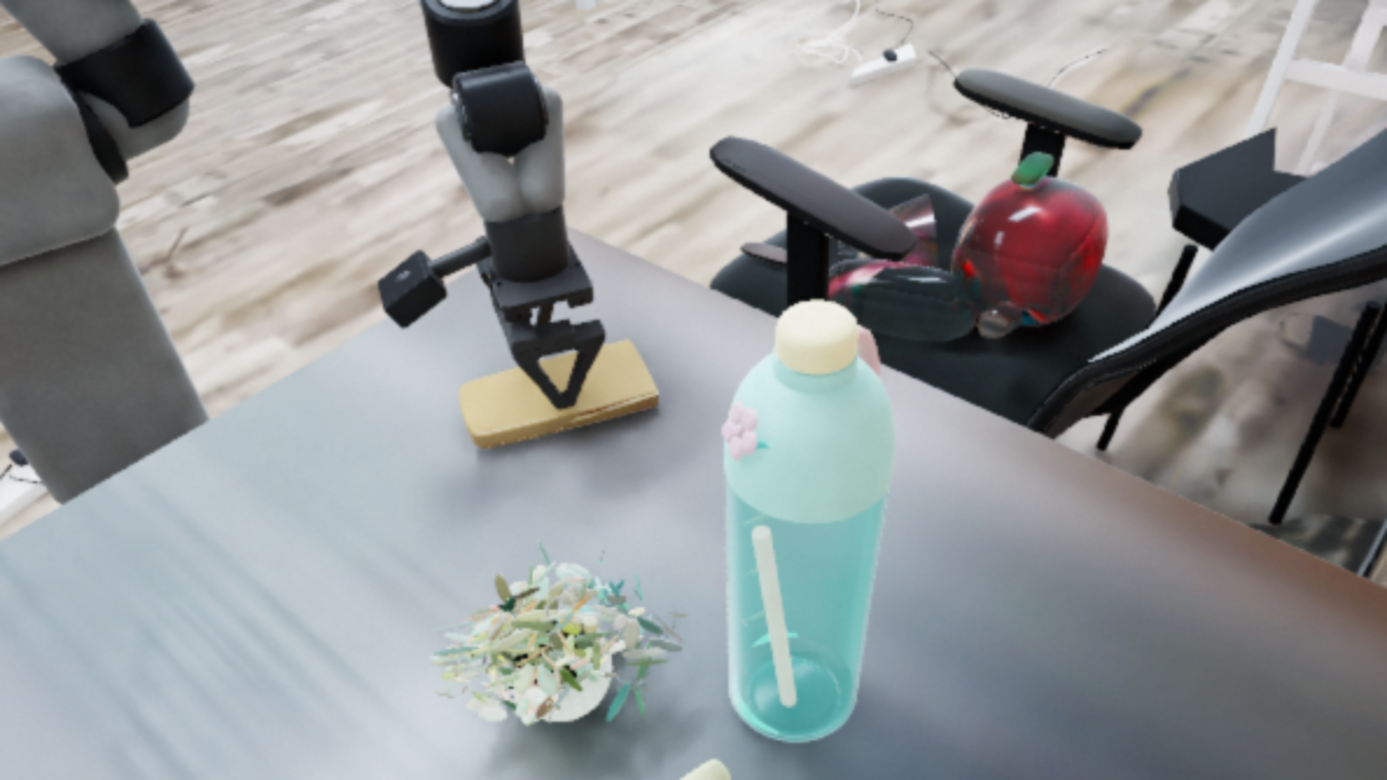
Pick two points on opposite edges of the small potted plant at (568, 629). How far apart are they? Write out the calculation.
Actual size ≈ 12.0 cm
Edge pixels: (478, 713), (623, 579)
Apparent size = √((623 - 478)² + (713 - 579)²) = 197 px
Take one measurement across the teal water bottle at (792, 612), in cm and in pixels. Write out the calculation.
Actual size ≈ 7.4 cm
Edge pixels: (726, 608), (868, 617)
Apparent size = √((868 - 726)² + (617 - 608)²) = 142 px
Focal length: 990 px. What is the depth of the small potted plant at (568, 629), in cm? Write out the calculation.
Distance = focal length × actual size / apparent size = 990 × 12.0 / 197 = 60.3 cm
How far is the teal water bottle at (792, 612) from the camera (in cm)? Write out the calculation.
Distance = focal length × actual size / apparent size = 990 × 7.4 / 142 = 51.6 cm
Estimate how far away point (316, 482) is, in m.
0.760
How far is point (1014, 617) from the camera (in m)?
0.631
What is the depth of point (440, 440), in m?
0.786
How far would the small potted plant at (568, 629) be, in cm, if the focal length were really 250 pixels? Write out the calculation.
Distance = focal length × actual size / apparent size = 250 × 12.0 / 197 = 15.2 cm
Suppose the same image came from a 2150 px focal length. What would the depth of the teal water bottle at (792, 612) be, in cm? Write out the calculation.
Distance = focal length × actual size / apparent size = 2150 × 7.4 / 142 = 112.0 cm
